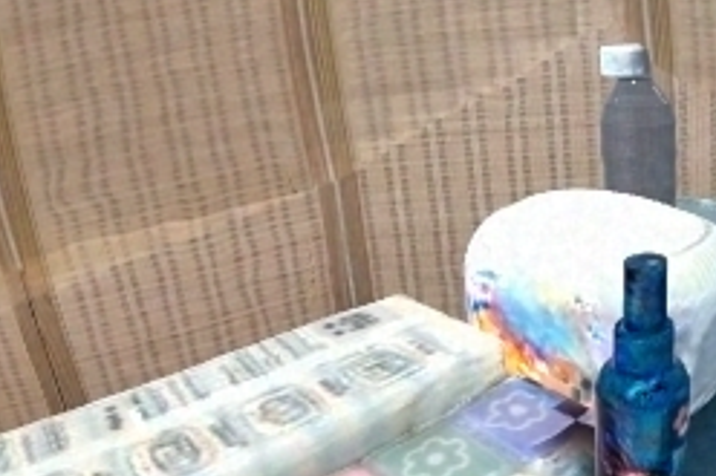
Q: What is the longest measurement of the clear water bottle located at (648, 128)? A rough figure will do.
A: 0.09 m
